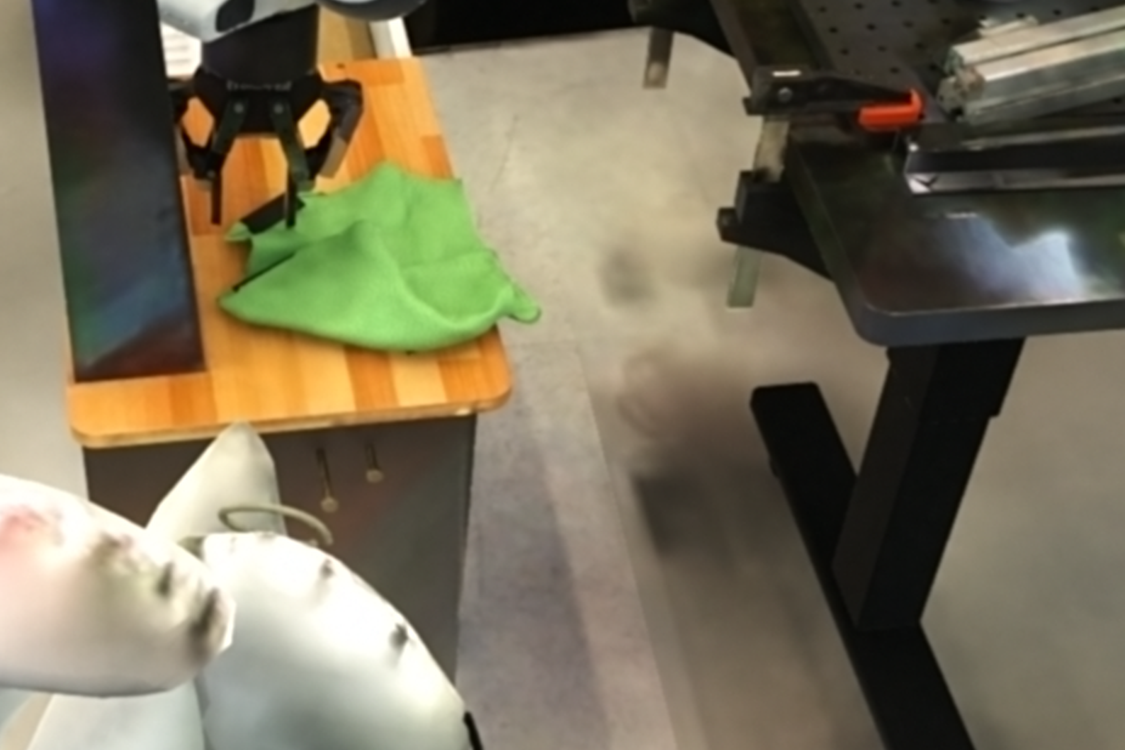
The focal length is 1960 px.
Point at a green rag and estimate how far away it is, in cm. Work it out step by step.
Position in the image: (388, 244)
Edge pixels: (227, 233), (506, 272)
Apparent size = sqrt((506 - 227)^2 + (272 - 233)^2) = 282 px
Physical size: about 20.0 cm
Depth = focal length * physical size / apparent size = 1960 * 20.0 / 282 = 139.0 cm
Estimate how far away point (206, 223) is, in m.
1.409
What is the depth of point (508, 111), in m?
2.461
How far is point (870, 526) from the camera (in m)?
1.700
